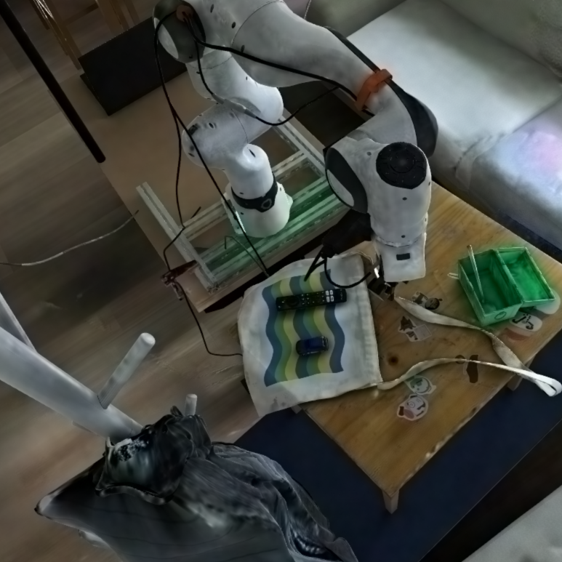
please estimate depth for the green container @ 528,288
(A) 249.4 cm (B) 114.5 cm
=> B
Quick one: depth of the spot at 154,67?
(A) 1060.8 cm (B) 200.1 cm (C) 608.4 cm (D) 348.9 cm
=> B
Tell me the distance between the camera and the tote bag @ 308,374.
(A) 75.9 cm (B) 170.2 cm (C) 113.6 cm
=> C
